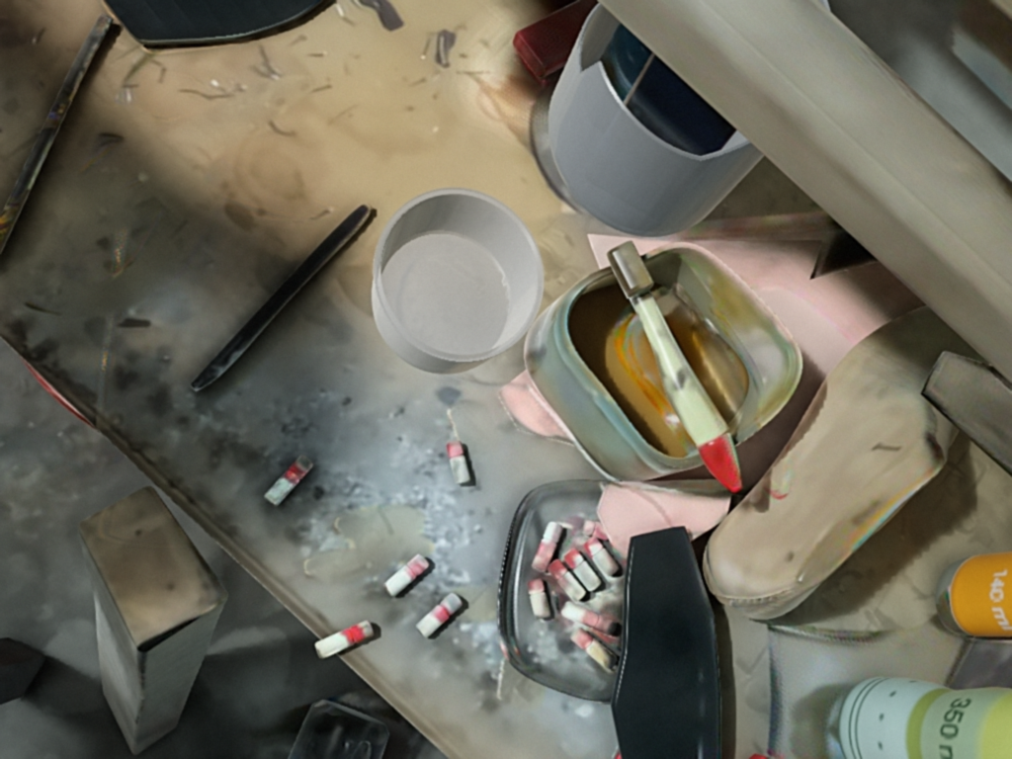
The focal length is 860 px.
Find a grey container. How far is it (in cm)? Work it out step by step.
Location: (597, 135)
Opposite edges: (560, 76), (708, 213)
Span in pixels = √((708 - 560)² + (213 - 76)²) = 202 px
Real span ≈ 11.7 cm
Depth = focal length · real span / span in pixels = 860 · 11.7 / 202 = 49.8 cm
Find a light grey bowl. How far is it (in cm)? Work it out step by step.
Location: (460, 287)
Opposite edges: (457, 187), (457, 373)
Span in pixels = 373 - 187 = 186 px
Real span ≈ 9.8 cm
Depth = focal length · real span / span in pixels = 860 · 9.8 / 186 = 45.3 cm
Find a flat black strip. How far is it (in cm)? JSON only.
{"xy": [658, 667], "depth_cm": 44.1}
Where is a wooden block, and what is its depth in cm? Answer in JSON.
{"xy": [155, 653], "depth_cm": 43.2}
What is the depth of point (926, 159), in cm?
27.6
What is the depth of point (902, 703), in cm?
44.5
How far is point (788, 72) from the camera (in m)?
0.265
